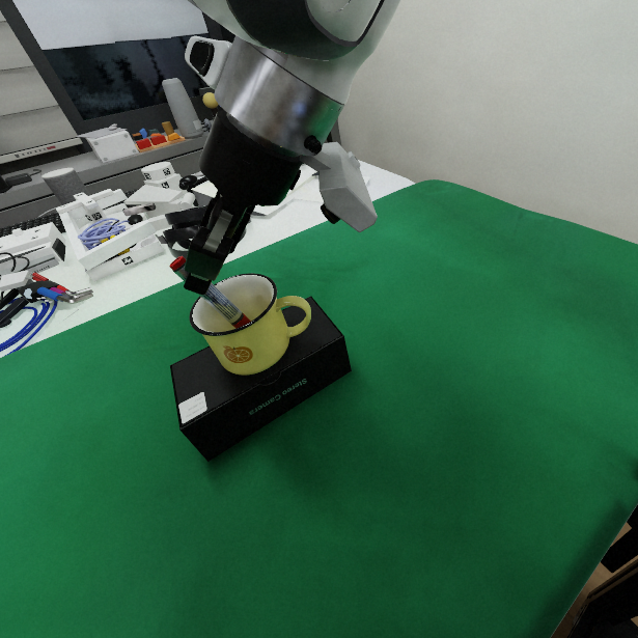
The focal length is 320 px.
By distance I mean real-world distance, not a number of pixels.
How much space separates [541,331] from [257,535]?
433 millimetres

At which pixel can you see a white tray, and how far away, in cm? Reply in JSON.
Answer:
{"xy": [142, 249], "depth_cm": 84.2}

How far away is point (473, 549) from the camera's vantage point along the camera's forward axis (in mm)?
317

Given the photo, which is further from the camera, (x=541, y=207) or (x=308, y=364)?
(x=541, y=207)

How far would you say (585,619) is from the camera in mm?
671

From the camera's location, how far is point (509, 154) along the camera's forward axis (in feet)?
3.817

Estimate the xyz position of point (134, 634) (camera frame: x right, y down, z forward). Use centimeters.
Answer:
(-14.2, 24.7, 35.7)

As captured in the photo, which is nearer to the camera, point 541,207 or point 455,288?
point 455,288

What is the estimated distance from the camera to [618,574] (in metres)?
0.595

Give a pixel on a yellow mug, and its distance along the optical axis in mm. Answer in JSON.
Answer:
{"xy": [249, 350], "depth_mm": 370}

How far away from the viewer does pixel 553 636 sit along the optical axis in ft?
2.550

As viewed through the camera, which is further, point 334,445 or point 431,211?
point 431,211

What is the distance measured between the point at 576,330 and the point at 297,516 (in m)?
0.435

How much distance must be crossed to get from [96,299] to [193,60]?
0.679m

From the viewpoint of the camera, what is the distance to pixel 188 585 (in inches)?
14.46

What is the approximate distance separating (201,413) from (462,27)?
62.99 inches

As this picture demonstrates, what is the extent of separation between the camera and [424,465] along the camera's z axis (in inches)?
14.60

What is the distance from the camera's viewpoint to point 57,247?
2.932 feet

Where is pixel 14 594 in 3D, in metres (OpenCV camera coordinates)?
(-0.269, 0.236, 0.405)
